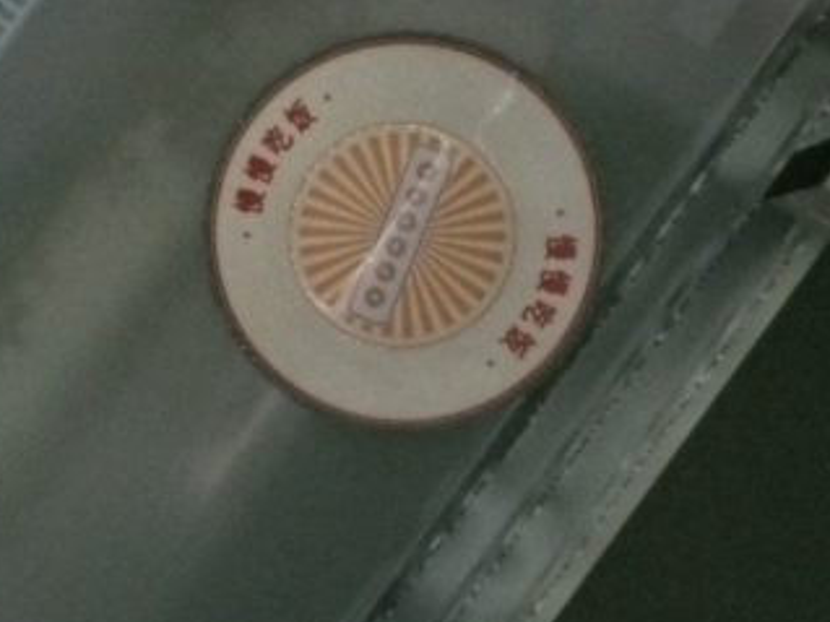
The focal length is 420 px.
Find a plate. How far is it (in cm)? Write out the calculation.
Location: (399, 180)
Edge pixels: (203, 231), (608, 231)
Apparent size = 608 - 203 = 405 px
True size: about 19.8 cm
Depth = focal length * true size / apparent size = 420 * 19.8 / 405 = 20.5 cm
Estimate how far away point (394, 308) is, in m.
0.222
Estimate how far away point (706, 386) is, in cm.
22.3
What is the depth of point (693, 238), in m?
0.227
